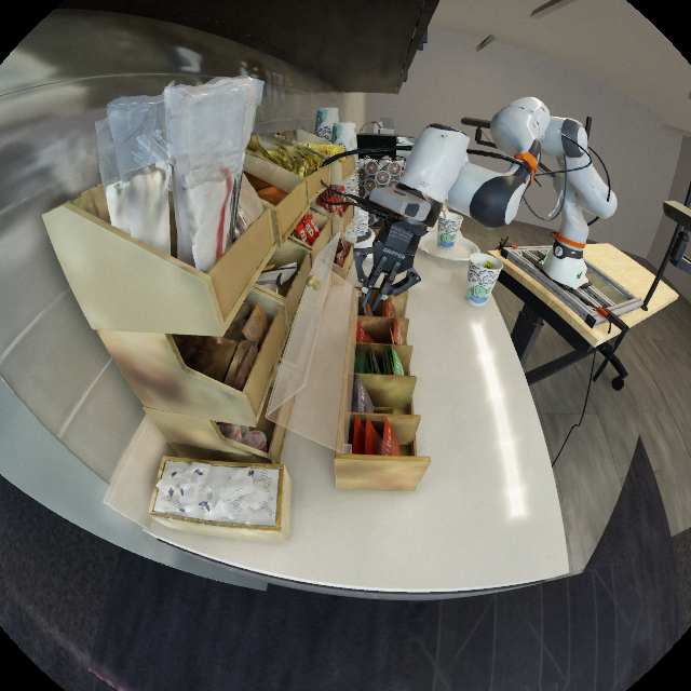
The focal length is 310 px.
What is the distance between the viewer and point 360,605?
33.18 inches

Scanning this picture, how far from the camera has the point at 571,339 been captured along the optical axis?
840 millimetres

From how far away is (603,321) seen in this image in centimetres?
78.4

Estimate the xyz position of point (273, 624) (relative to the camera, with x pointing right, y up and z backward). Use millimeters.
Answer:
(-262, -1020, -770)

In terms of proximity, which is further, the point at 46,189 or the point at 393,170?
the point at 393,170

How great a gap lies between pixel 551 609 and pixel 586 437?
97.8cm

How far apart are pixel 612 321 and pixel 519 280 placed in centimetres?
39.3

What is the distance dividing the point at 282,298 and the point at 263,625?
1167 millimetres

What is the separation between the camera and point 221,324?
223 mm

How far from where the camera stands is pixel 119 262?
185 mm

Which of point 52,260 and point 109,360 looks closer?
point 52,260

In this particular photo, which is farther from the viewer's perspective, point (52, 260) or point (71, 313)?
point (71, 313)

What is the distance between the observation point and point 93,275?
0.636 ft

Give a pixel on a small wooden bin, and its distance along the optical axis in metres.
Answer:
(243, 533), 0.305 metres

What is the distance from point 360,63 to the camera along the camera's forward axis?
661mm

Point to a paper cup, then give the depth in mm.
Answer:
(479, 287), 672 mm

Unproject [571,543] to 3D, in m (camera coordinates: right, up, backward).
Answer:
(1.023, -0.896, -0.911)

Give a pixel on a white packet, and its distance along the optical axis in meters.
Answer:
(191, 491), 0.309 meters

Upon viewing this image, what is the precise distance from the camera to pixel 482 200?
422 mm

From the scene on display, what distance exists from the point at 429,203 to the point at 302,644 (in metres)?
1.349
